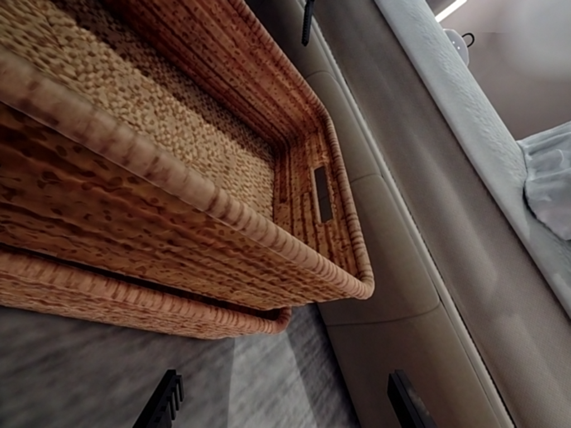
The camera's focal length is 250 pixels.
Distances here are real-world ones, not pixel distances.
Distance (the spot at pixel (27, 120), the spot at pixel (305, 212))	10.4 inches
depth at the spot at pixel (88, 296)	7.1 inches
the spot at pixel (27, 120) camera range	3.1 inches
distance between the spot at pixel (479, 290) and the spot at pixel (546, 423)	7.3 inches
